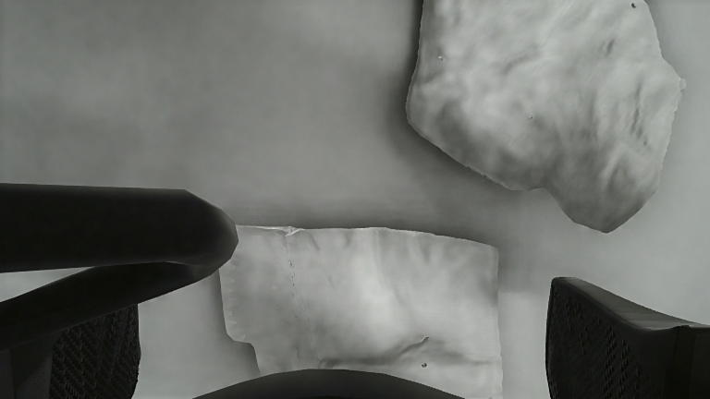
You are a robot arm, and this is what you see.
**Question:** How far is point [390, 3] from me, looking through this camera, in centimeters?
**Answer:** Close to 16.5 centimeters.

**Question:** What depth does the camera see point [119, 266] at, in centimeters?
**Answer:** That's 7.4 centimeters.

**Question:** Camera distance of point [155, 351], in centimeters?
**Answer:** Somewhere near 22.4 centimeters.

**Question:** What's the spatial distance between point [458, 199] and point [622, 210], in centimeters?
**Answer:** Estimated: 5.1 centimeters.

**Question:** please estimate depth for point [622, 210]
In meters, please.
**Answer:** Roughly 0.147 meters from the viewpoint.

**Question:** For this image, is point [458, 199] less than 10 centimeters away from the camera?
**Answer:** No.

